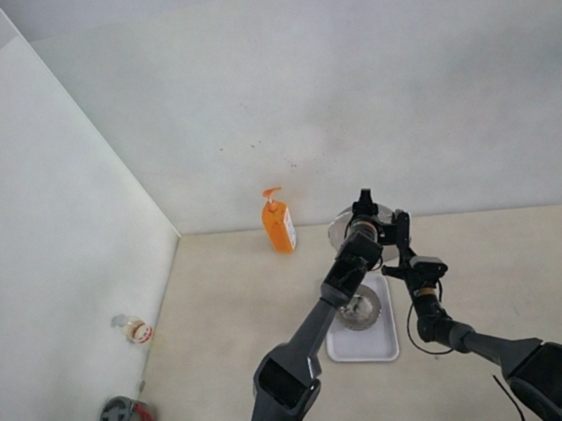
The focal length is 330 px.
Q: Tell me how far into the scene the orange soap bottle @ column 272, row 220 sits, measured from the camera. In centimeters, please.
A: Measured from the camera, the orange soap bottle @ column 272, row 220 is 101.6 cm away.
Q: Tell me how far into the scene the water bottle @ column 142, row 336 sits, measured from the camera. In centimeters, please.
A: Measured from the camera, the water bottle @ column 142, row 336 is 93.9 cm away.
Q: Tell me how far into the scene the point at column 159, row 367 sits, measured from the camera. In centimeters, please.
A: Measured from the camera, the point at column 159, row 367 is 100.6 cm away.
Q: Tell me how far into the scene the point at column 324, row 393 sits, measured from the camera. In centimeters, please.
A: Measured from the camera, the point at column 324, row 393 is 87.1 cm away.
Q: Tell me how far into the scene the point at column 535, row 217 sits, measured from the camera. In centimeters, please.
A: Measured from the camera, the point at column 535, row 217 is 105.7 cm away.
